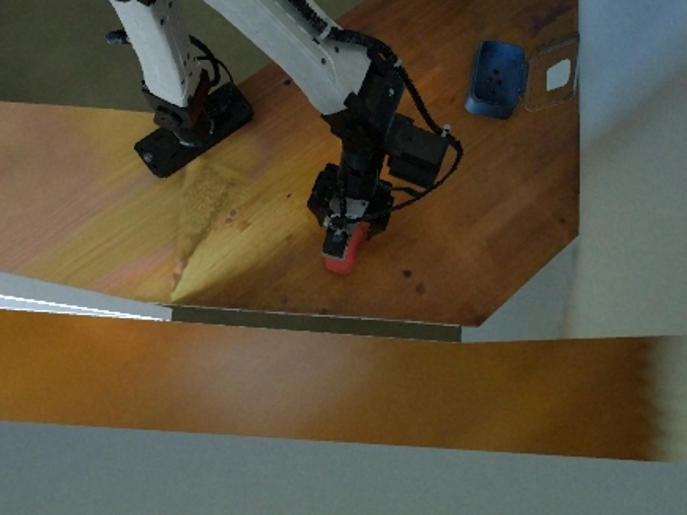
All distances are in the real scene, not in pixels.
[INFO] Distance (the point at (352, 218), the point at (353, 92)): 14.6cm
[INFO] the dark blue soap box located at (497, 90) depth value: 74.6cm
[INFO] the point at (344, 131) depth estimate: 44.4cm
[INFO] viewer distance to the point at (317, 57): 38.2cm
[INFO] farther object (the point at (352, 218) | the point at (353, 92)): The point at (352, 218)
